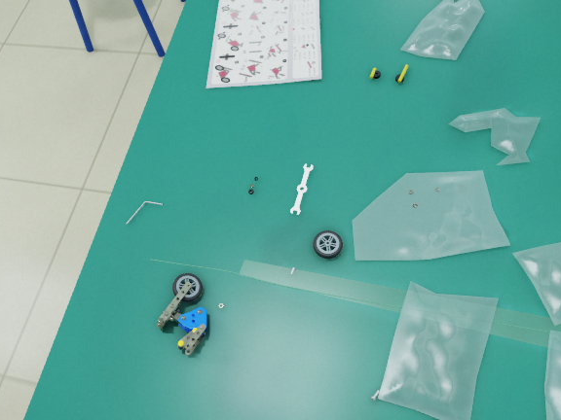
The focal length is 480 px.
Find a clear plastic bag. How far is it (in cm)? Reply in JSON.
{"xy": [459, 23], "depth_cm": 69.8}
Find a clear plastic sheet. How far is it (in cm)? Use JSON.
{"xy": [443, 216], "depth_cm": 57.0}
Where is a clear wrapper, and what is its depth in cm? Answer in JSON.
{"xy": [506, 132], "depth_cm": 60.9}
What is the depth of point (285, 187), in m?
0.623
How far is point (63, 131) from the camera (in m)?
1.692
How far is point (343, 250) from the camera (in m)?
0.573
